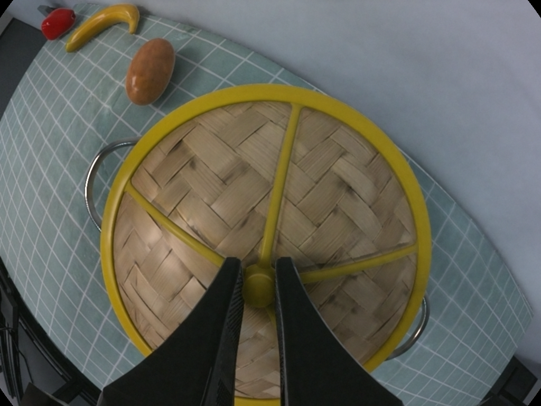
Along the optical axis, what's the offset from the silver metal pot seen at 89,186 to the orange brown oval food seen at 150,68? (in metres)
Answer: Around 0.037 m
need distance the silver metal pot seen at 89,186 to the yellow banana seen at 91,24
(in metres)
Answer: Around 0.348 m
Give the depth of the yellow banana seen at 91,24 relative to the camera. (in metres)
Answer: Around 0.219 m
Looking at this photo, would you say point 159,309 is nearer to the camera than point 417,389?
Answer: Yep
